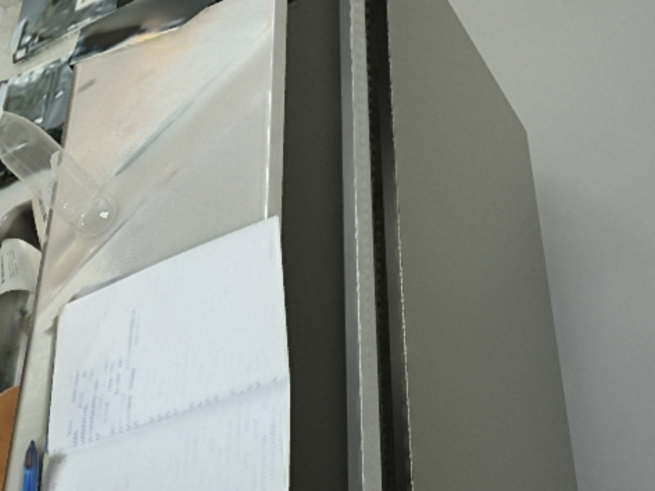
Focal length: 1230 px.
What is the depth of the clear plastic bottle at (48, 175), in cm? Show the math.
Physical size ≈ 6.0 cm
Edges: (33, 192), (69, 154)
Apparent size = √((69 − 33)² + (192 − 154)²) = 52 px
Depth = focal length × physical size / apparent size = 1230 × 6.0 / 52 = 141.9 cm
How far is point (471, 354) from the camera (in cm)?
180.6
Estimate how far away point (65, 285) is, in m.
1.452
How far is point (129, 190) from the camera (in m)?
1.486
